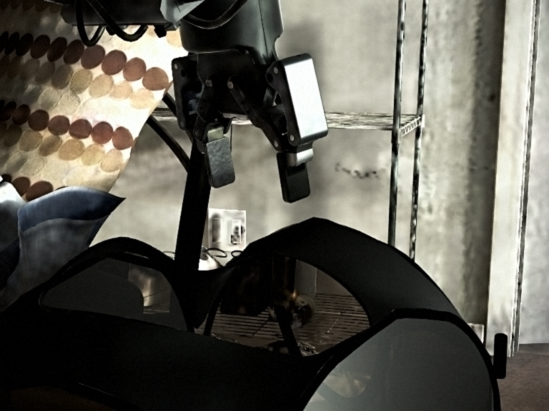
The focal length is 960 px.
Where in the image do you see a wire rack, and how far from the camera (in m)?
[334, 122], 2.079 m

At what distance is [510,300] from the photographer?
7.763ft

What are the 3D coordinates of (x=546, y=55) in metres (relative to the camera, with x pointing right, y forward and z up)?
(0.674, 2.383, 0.373)

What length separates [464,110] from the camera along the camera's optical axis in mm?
2346

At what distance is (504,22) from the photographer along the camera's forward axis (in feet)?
7.431

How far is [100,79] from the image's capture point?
1175mm

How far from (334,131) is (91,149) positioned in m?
1.342

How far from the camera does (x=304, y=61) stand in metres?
0.655

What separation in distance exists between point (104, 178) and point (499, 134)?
1377 mm

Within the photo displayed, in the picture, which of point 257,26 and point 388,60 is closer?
point 257,26

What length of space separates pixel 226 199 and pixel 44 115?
1386 millimetres

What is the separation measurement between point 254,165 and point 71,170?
4.529 feet

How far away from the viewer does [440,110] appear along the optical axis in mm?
2361

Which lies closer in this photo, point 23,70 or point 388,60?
point 23,70

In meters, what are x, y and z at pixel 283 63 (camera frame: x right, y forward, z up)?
(0.006, 0.645, 0.095)

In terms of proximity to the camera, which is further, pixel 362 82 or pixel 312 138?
pixel 362 82

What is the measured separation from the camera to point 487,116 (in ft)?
7.655

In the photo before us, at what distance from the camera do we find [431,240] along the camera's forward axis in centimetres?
242.0
